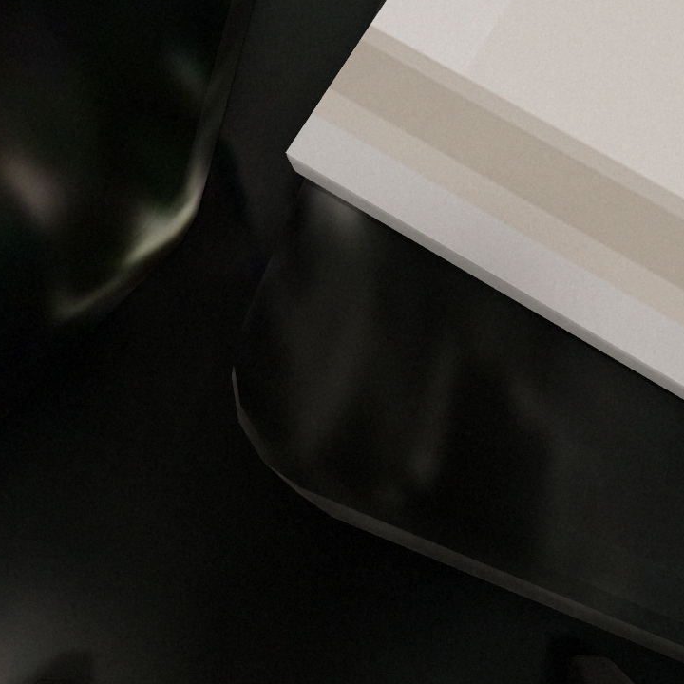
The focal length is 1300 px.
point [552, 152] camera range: 10cm
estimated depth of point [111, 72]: 12cm
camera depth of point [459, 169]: 10cm
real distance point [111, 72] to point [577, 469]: 6cm
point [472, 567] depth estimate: 11cm
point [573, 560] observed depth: 10cm
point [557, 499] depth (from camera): 10cm
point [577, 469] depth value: 10cm
